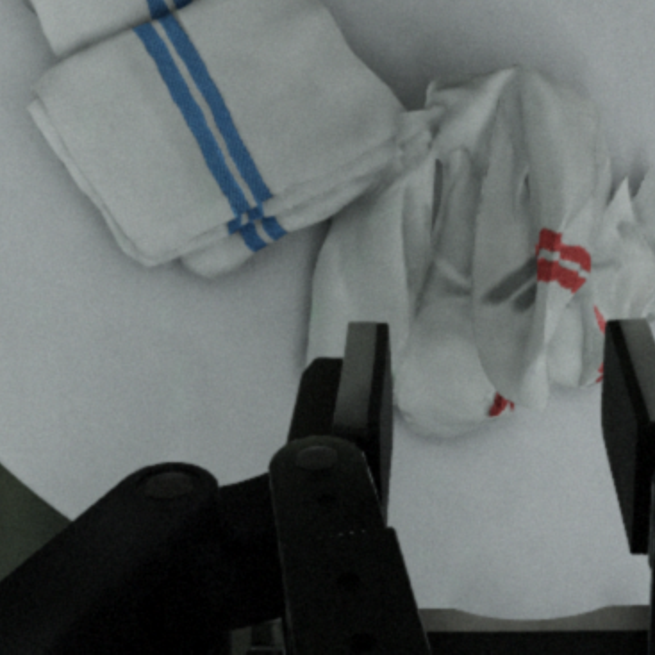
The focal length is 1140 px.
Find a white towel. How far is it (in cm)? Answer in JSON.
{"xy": [527, 211], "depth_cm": 64.7}
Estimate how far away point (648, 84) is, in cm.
72.7
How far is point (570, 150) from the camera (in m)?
0.59
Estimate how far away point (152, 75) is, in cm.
64.1
